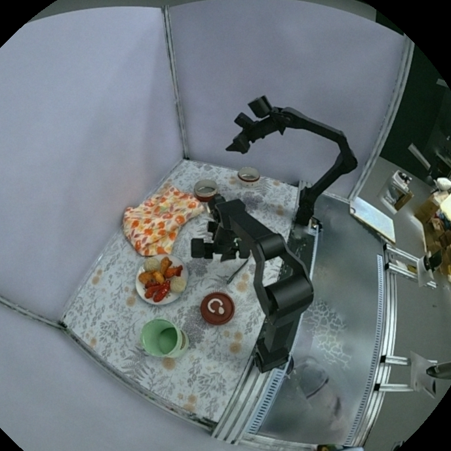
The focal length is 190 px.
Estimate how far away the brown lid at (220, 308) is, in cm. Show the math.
Actual span ≈ 11.2 cm
Endpoints: (200, 308), (234, 308)
Apparent span = 234 − 200 = 34 px
Distance from the camera = focal length × actual span / apparent span = 190 × 11.2 / 34 = 62.6 cm
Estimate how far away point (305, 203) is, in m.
0.702
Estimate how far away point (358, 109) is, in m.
0.543
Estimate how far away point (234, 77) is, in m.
0.690
